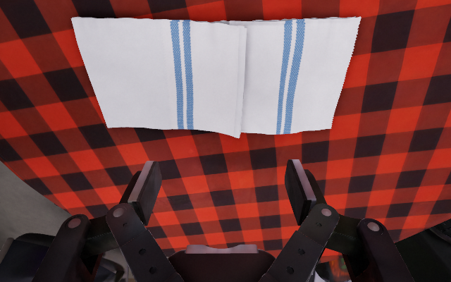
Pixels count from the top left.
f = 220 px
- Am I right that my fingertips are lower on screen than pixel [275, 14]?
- yes
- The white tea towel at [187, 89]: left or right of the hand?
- left
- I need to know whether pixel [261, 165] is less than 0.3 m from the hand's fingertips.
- yes
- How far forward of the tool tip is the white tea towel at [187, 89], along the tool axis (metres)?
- approximately 0.135 m
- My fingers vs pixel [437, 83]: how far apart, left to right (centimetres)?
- right: 27.5 cm
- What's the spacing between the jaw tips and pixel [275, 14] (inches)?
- approximately 7.1 in
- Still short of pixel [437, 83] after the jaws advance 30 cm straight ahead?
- no
